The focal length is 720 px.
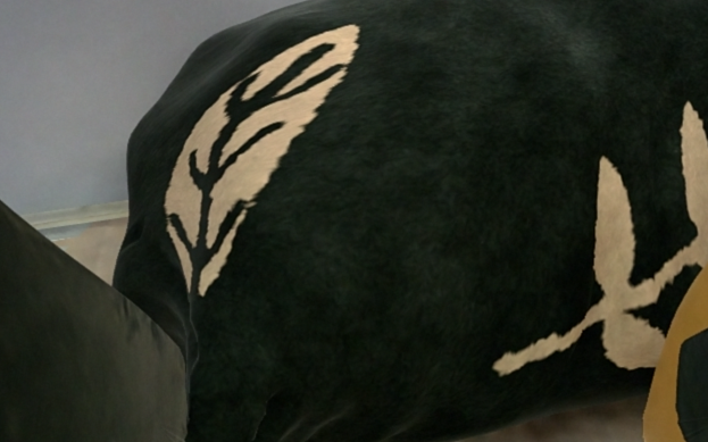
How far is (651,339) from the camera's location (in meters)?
0.296

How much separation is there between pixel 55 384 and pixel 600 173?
25.3 cm

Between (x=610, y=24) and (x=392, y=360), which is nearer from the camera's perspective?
(x=392, y=360)

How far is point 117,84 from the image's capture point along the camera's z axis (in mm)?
533

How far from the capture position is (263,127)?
0.907 ft

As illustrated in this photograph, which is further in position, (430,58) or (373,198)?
(430,58)

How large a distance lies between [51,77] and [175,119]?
0.217 m

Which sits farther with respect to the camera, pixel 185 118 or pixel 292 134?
pixel 185 118

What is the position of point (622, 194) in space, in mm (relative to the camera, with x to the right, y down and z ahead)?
(106, -10, 283)

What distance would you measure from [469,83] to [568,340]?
11.0cm

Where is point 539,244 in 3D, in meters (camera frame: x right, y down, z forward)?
(0.070, 0.009, 0.271)

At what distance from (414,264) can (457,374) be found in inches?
2.26

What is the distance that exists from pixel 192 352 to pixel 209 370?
28 mm

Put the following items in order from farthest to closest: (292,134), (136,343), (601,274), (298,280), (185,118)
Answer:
(185,118)
(601,274)
(292,134)
(298,280)
(136,343)

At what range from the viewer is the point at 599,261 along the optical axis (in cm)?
28.6

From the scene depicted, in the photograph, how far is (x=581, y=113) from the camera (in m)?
0.264

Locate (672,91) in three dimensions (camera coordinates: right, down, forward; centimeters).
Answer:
(13.2, -5.4, 29.8)

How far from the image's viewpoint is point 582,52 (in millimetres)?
281

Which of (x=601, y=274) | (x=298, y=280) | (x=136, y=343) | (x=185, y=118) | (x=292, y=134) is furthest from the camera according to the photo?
(x=185, y=118)

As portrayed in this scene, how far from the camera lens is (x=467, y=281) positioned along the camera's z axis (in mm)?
265

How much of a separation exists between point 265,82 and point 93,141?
29.9 cm

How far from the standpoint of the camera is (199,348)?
238mm

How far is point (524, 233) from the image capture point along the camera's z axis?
26.8cm
